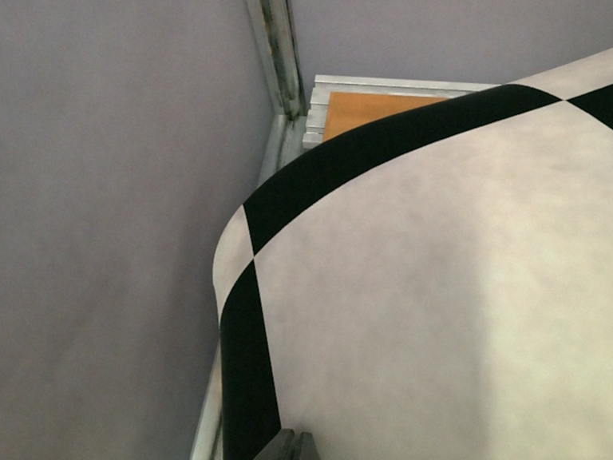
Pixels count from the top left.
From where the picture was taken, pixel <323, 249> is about 149 millimetres away.
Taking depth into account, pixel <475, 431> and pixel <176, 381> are 223 millimetres apart.
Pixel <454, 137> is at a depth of 142 millimetres.
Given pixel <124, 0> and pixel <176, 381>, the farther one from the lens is pixel <176, 381>.
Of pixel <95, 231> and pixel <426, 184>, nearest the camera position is pixel <426, 184>.
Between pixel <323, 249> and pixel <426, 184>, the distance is 46 millimetres.
